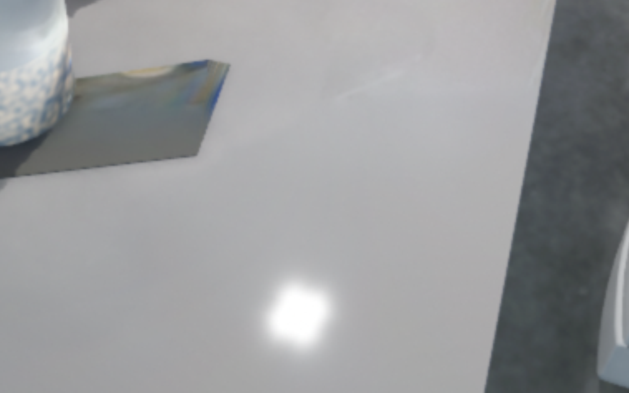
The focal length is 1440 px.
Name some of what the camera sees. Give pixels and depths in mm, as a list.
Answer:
- flat gray sheet [145,121]: 1570 mm

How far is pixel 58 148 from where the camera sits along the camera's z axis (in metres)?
1.544

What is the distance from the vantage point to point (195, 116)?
1.577 m

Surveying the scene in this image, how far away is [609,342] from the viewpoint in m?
2.273

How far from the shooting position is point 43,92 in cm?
150.7

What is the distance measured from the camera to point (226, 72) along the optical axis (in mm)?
1616

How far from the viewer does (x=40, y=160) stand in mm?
1535

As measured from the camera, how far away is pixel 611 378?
90.74 inches

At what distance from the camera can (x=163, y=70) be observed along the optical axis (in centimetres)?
161.3
